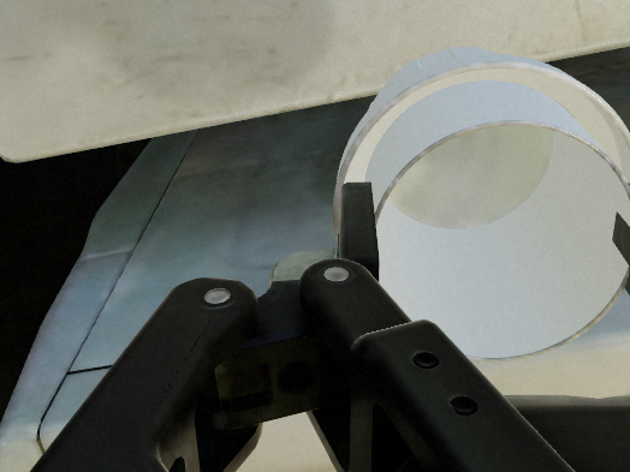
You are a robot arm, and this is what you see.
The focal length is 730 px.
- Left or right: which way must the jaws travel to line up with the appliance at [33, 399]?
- Left.
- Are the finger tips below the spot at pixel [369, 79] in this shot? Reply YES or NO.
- YES.
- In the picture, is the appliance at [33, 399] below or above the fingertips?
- Below.
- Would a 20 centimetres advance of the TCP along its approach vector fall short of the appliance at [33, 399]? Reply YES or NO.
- NO.
